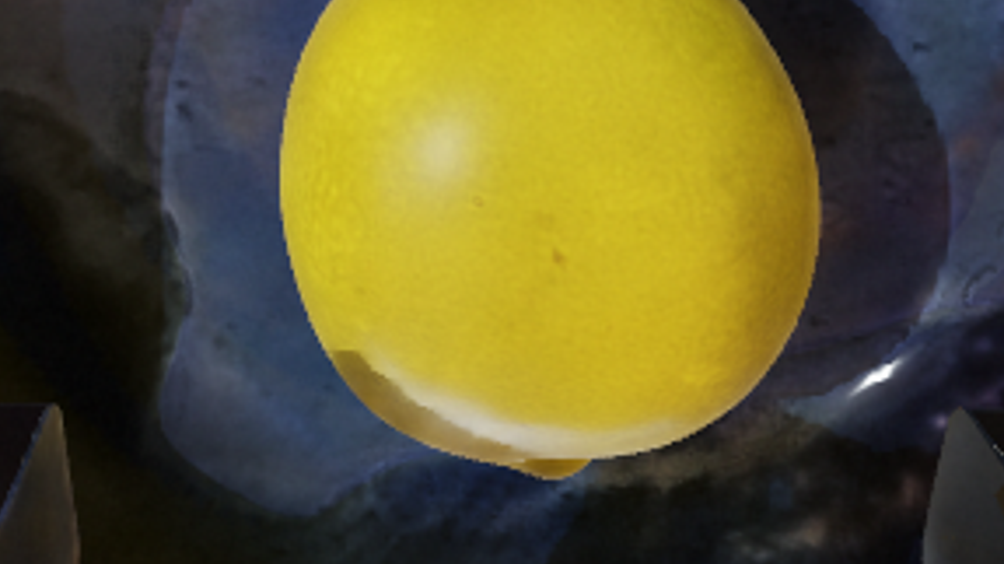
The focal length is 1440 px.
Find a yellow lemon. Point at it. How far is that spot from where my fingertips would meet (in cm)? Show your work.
Where the fingertips would meet: at (497, 406), depth ~ 15.5 cm
Yellow lemon: at (578, 96), depth ~ 15.4 cm
Forward = object depth - fingertip depth = 15.4 - 15.5 = -0.1 cm
Right of the fingertips ~ 0.9 cm
Down from the fingertips ~ -3.3 cm
Total distance = sqrt(forward**2 + right**2 + down**2) = sqrt((-0.1)**2 + 0.9**2 + (-3.3)**2) = 3.4 cm
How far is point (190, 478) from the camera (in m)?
0.213
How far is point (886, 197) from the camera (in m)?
0.216
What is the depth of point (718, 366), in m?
0.166
